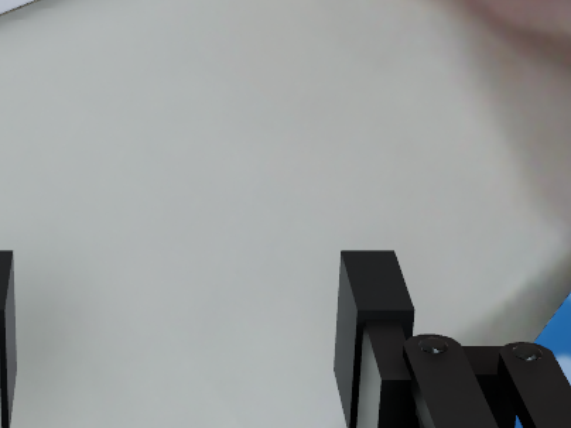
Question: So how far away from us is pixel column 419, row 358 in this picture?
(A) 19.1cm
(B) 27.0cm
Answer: A

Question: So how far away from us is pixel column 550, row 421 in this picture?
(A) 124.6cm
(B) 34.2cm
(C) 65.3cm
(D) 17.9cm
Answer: D

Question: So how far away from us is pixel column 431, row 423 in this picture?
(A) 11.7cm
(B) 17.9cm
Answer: B

